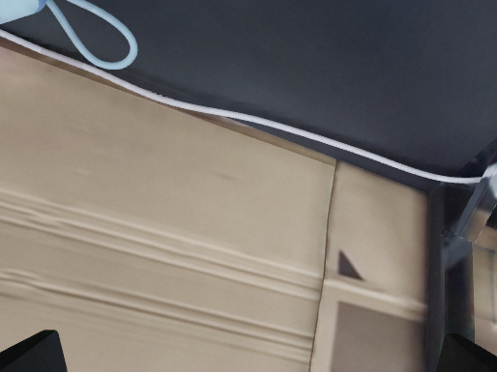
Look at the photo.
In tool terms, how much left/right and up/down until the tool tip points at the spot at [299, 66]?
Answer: Right: 30 millimetres, up: 5 millimetres.
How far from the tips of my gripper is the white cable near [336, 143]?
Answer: 407 millimetres.
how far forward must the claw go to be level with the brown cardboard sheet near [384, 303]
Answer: 300 millimetres.
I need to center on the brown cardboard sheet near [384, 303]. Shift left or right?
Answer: Right.
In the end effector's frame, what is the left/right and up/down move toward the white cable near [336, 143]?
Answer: Right: 71 millimetres, down: 76 millimetres.
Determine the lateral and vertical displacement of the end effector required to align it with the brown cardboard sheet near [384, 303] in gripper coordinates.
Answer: Right: 114 millimetres, down: 216 millimetres.
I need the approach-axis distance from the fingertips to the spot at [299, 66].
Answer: 372 millimetres.
